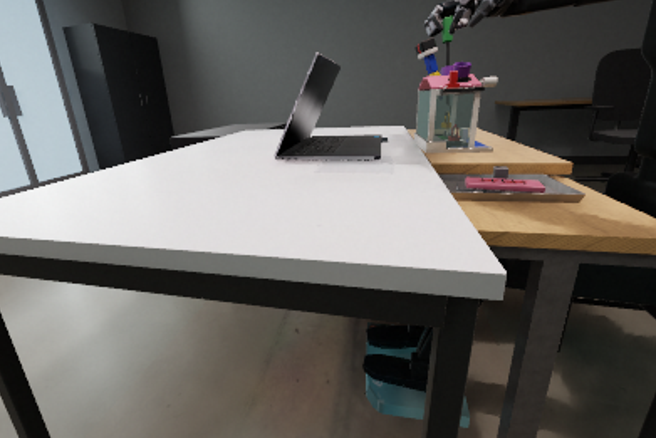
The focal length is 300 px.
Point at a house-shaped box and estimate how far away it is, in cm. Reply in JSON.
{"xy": [438, 101], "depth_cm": 69.9}
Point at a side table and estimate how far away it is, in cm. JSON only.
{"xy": [519, 230], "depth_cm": 38.9}
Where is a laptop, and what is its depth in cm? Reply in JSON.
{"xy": [289, 148], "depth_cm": 83.1}
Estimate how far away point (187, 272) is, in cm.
33.4
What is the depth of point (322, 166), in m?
0.659
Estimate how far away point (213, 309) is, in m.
1.360
